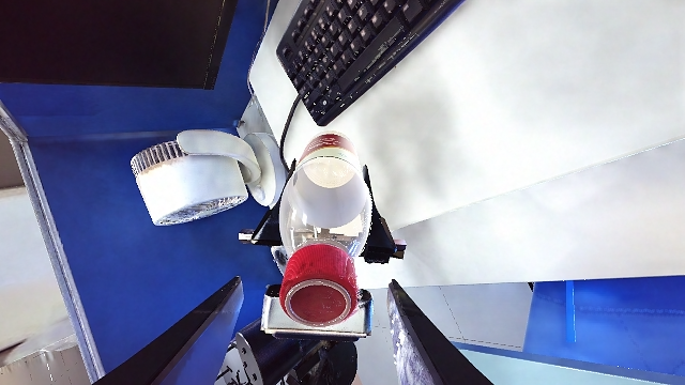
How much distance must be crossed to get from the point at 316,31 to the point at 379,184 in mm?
233

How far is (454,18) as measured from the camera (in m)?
0.230

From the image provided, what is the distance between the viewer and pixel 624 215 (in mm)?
223

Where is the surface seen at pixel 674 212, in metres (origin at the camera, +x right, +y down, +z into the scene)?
(0.300, 0.018, 0.202)

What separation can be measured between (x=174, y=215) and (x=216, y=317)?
48.4 centimetres

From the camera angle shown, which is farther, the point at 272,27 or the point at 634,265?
the point at 272,27

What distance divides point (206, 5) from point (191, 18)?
0.074 feet

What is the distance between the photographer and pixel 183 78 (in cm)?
31.3

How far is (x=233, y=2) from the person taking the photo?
24.9 centimetres

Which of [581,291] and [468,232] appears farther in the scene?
[581,291]

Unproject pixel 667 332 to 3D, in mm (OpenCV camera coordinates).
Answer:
(616, 265, 425)

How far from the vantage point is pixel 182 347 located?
2.53 inches

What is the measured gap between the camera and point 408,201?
1.048ft

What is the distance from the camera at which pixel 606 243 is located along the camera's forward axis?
23.7 cm

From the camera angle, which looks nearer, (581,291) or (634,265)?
(634,265)

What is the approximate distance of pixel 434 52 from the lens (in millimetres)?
250

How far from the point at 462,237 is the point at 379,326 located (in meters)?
1.589
